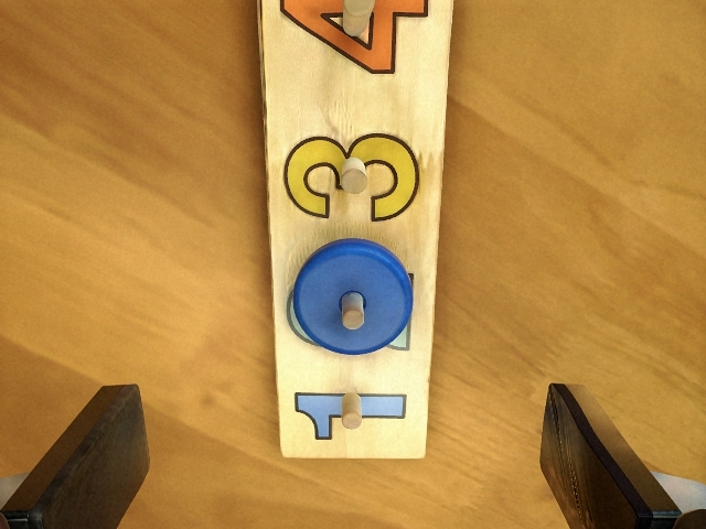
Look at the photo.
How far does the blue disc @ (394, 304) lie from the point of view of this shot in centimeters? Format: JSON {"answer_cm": 17.4}
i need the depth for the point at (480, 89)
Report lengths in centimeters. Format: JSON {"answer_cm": 17.4}
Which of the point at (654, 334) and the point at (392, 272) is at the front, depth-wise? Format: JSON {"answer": "point at (392, 272)"}
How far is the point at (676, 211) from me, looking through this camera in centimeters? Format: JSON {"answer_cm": 18.6}
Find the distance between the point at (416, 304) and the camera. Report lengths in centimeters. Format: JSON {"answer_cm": 18.5}
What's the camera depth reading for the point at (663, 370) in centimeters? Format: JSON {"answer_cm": 20.6}
